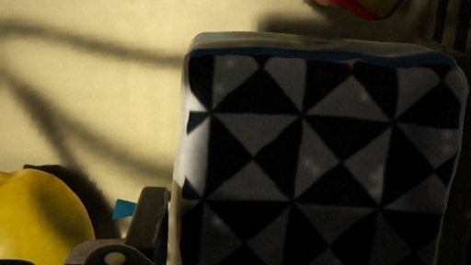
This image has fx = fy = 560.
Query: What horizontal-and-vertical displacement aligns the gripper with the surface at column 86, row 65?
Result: left 0.083 m, up 0.029 m
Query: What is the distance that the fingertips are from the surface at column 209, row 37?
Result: about 0.064 m
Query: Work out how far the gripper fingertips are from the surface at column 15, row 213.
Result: about 0.106 m
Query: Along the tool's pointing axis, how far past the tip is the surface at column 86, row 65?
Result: about 0.068 m
